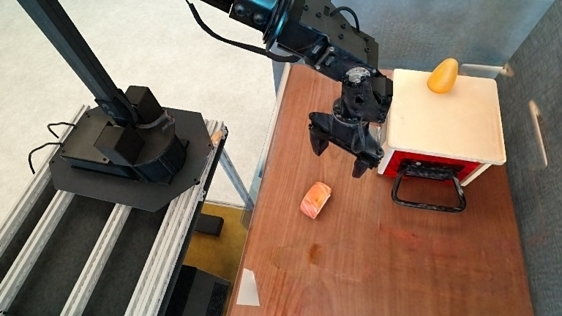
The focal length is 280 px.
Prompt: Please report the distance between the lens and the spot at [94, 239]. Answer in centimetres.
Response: approximately 48.9 cm

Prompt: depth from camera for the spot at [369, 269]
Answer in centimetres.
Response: approximately 40.2 cm

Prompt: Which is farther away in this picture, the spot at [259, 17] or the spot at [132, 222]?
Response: the spot at [132, 222]

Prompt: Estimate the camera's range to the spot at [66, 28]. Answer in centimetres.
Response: approximately 27.1 cm

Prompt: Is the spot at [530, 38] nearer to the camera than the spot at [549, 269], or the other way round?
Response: the spot at [549, 269]

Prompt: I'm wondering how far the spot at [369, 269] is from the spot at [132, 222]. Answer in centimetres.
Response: approximately 39.8 cm

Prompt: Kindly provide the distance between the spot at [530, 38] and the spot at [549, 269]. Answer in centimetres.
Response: approximately 35.2 cm

